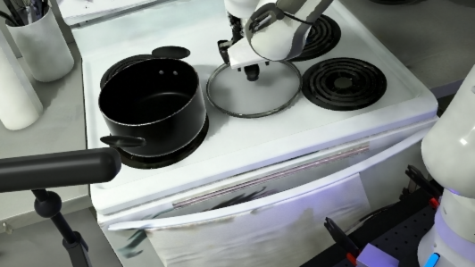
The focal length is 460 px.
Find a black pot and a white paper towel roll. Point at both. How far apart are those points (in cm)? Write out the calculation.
Black pot: pixel (154, 117), depth ≈ 107.1 cm
White paper towel roll: pixel (1, 92), depth ≈ 107.7 cm
Difference across the image ≈ 36.5 cm
Depth difference = 107.7 − 107.1 = 0.6 cm
Total distance = √(difference across the image² + depth difference²) = √(36.5² + 0.6²) = 36.5 cm
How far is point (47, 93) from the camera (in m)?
1.250
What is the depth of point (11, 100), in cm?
109.9
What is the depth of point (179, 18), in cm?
133.3
